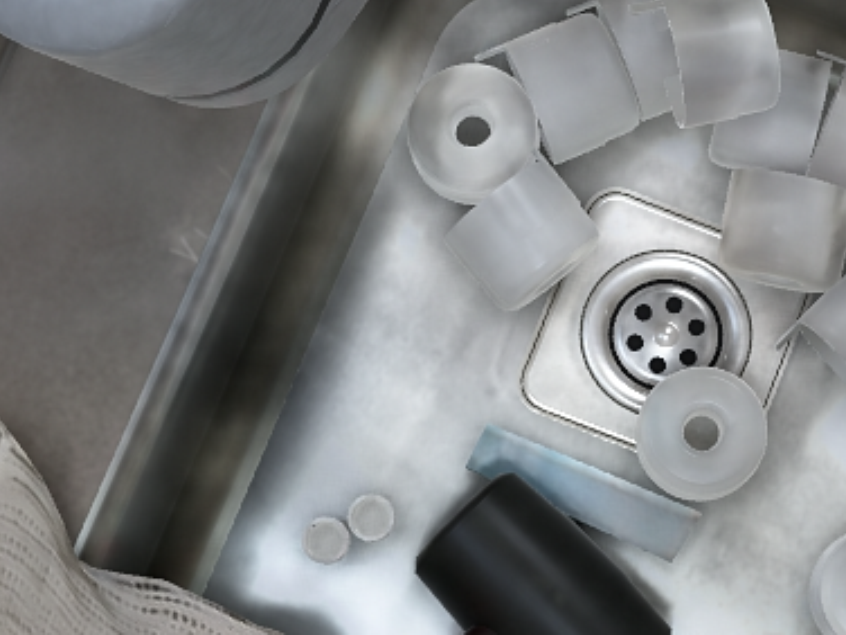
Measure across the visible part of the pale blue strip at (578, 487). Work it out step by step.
Actual size ≈ 9.4 cm
Endpoints: (477, 442), (686, 537)
Apparent size = √((686 - 477)² + (537 - 442)²) = 230 px
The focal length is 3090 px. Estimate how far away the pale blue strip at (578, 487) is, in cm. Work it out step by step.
Depth = focal length · actual size / apparent size = 3090 · 9.4 / 230 = 126.3 cm
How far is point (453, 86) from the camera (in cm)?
124.3
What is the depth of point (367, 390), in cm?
126.7
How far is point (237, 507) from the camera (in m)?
1.26
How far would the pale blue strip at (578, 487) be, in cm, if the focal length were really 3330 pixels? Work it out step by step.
Depth = focal length · actual size / apparent size = 3330 · 9.4 / 230 = 136.1 cm
